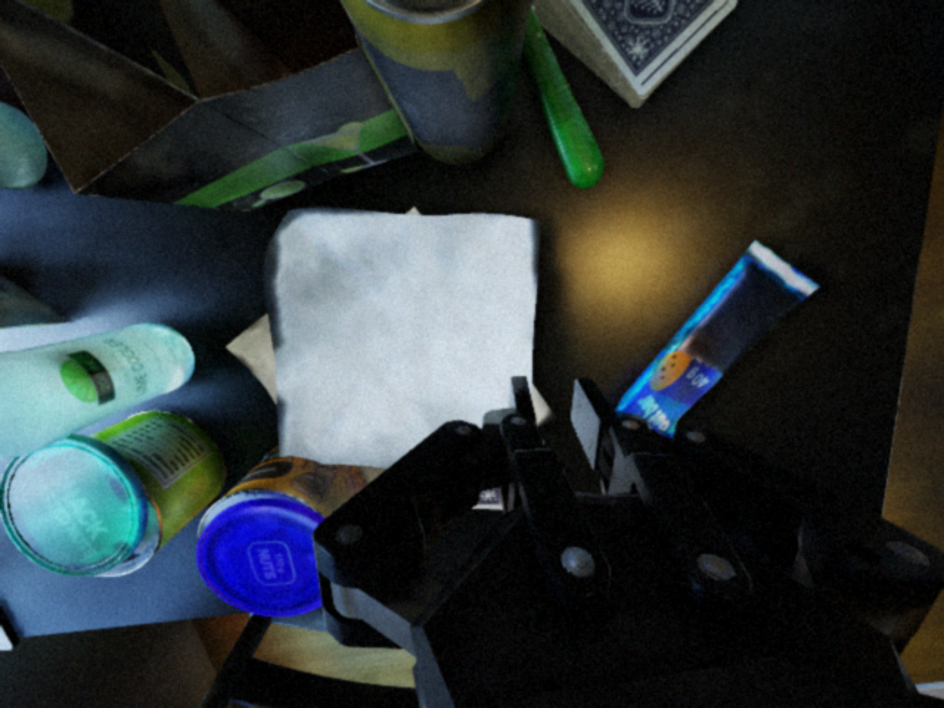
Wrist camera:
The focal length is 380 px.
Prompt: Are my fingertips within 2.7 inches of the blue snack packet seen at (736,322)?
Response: No

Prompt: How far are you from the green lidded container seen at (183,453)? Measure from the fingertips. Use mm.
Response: That's about 246 millimetres.

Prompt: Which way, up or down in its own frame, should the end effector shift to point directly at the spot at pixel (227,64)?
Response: In the tool frame, the vertical direction toward the spot at pixel (227,64) is up.

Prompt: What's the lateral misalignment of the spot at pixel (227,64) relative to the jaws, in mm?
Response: Close to 128 millimetres left.

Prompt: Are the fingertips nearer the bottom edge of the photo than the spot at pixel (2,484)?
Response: No.

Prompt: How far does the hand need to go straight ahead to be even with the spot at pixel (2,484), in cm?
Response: 1.6 centimetres or so.

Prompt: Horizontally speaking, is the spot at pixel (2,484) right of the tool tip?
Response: No

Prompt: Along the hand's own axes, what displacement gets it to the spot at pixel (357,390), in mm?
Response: The hand-frame displacement from the fingertips to the spot at pixel (357,390) is 114 millimetres left, 33 millimetres down and 74 millimetres forward.

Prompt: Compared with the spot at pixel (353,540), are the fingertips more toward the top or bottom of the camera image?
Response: The fingertips are closer to the top edge than the spot at pixel (353,540).

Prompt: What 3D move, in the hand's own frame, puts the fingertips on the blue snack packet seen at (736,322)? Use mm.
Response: The hand-frame displacement from the fingertips to the blue snack packet seen at (736,322) is 128 millimetres right, 16 millimetres up and 76 millimetres forward.

